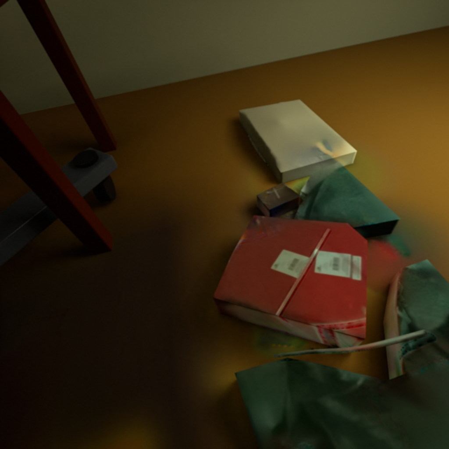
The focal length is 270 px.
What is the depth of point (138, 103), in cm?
106.1
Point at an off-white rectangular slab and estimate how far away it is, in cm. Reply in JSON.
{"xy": [284, 134], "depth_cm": 70.7}
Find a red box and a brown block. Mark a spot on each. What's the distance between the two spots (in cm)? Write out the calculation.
Red box: at (260, 262), depth ≈ 47.1 cm
Brown block: at (278, 203), depth ≈ 59.7 cm
Offset in the image plane ≈ 12.8 cm
Depth offset = 59.7 - 47.1 = 12.6 cm
Total distance = √(offset in the image plane² + depth offset²) = √(12.8² + 12.6²) = 18.0 cm
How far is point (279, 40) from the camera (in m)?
1.10
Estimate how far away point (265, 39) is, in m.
1.08
